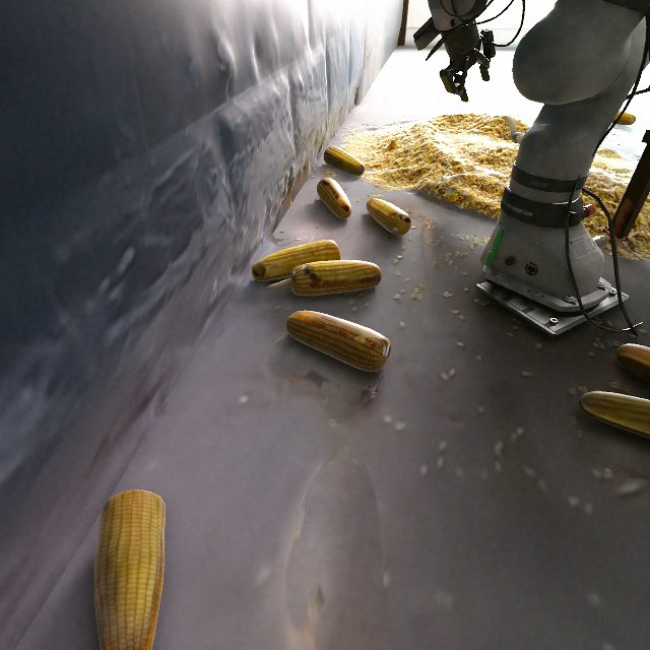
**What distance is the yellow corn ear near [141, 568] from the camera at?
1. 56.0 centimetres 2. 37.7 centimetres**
2.

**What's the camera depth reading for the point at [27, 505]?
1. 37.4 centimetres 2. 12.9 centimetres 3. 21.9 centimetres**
1.

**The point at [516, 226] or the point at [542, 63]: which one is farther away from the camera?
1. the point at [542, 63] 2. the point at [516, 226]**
2.

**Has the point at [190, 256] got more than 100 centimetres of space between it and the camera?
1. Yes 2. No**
2.

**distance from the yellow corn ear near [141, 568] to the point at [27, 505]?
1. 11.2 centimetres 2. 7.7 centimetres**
1.

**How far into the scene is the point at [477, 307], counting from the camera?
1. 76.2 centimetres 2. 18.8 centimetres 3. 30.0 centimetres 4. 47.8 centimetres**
1.

